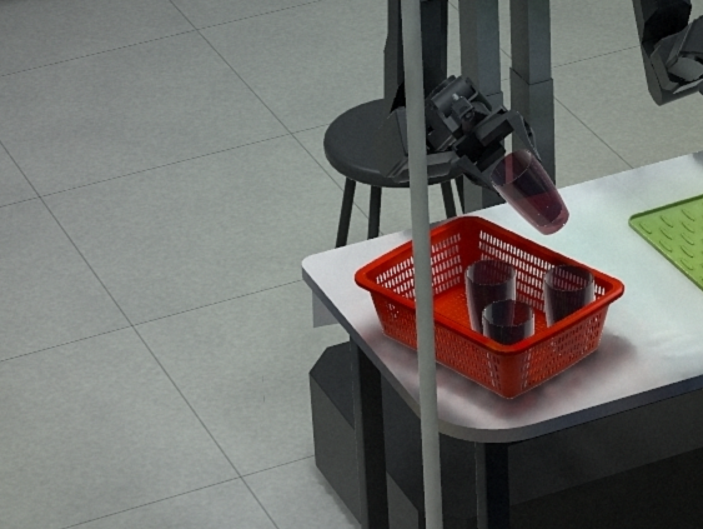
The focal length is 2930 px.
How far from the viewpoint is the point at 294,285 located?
6.075 meters

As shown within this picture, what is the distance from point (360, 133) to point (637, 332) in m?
1.301

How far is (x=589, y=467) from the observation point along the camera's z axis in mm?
5054

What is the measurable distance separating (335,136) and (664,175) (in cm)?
94.7

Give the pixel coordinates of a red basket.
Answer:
[473, 359]

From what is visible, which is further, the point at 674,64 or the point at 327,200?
the point at 327,200

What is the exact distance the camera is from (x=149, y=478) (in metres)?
5.508

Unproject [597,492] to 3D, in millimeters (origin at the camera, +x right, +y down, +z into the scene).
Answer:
(423, 391, 5036)

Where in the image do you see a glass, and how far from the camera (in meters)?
[518,190], 4.370 meters

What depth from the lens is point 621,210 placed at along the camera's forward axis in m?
4.802

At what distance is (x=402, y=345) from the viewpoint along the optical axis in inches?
176.60

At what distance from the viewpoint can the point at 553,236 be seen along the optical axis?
474.1 cm

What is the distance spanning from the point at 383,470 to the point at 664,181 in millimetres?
672

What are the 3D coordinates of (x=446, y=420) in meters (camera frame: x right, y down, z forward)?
(0.140, 0.229, 4.305)

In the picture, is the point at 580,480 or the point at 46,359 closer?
the point at 580,480

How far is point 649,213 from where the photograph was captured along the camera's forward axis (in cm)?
478.3

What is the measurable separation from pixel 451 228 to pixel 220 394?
1.273 m

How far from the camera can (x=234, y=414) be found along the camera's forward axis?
18.625 feet

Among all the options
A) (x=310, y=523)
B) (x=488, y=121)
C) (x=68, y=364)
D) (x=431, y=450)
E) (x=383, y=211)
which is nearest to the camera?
(x=431, y=450)
